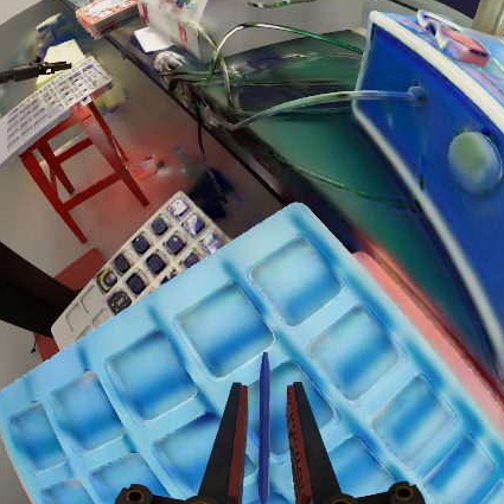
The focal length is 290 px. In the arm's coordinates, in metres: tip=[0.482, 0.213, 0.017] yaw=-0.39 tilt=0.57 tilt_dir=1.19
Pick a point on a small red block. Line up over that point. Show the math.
Small red block: at (448, 38)
Where the gripper would land: (267, 399)
Error right in the image ≈ 0.135 m
Error up in the image ≈ 0.209 m
Image right, in the arm's axes = (cos(yaw), sin(yaw)) = (cos(-0.39), sin(-0.39)) = (0.925, -0.380)
Image up, in the arm's axes = (-sin(yaw), cos(yaw)) = (0.380, 0.925)
Move = error right × image right + error up × image up = 0.135 × (0.925, -0.380) + 0.209 × (0.380, 0.925) = (0.204, 0.142) m
Goal = tip + move = (0.482, 0.213) + (0.204, 0.142) = (0.686, 0.355) m
Length of the move = √(0.204² + 0.142²) = 0.249 m
Lined up to begin with (within 0.02 m)? 0.249 ≥ 0.02, so no
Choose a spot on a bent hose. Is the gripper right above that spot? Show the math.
Bent hose: at (224, 39)
Where the gripper would land: (267, 399)
Error right in the image ≈ -0.049 m
Error up in the image ≈ 0.365 m
Image right, in the arm's axes = (cos(yaw), sin(yaw)) = (cos(-0.39), sin(-0.39)) = (0.925, -0.380)
Image up, in the arm's axes = (-sin(yaw), cos(yaw)) = (0.380, 0.925)
Move = error right × image right + error up × image up = -0.049 × (0.925, -0.380) + 0.365 × (0.380, 0.925) = (0.093, 0.356) m
Goal = tip + move = (0.482, 0.213) + (0.093, 0.356) = (0.575, 0.569) m
Length of the move = √(0.093² + 0.356²) = 0.368 m
Lined up (within 0.02 m)? 0.368 ≥ 0.02, so no
